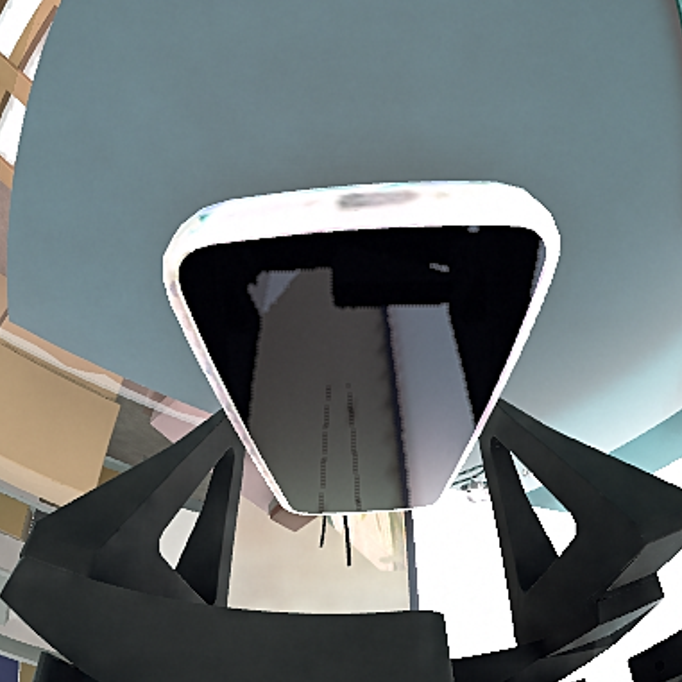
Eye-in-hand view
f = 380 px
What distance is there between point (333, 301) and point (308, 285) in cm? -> 0.6cm
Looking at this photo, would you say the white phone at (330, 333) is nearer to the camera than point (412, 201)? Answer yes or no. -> no
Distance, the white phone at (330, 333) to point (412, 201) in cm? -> 3.2cm
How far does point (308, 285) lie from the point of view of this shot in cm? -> 6.7cm
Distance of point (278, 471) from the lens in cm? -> 13.1cm
